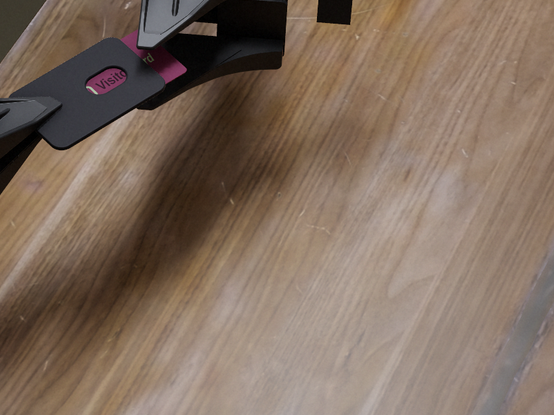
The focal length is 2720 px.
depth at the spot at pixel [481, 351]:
1.94 m.
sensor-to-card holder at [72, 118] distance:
1.87 m.
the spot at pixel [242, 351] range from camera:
1.94 m.
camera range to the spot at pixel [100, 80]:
1.90 m.
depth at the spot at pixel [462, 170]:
2.05 m.
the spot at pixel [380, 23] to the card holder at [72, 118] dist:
0.37 m.
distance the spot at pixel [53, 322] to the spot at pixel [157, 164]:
0.17 m.
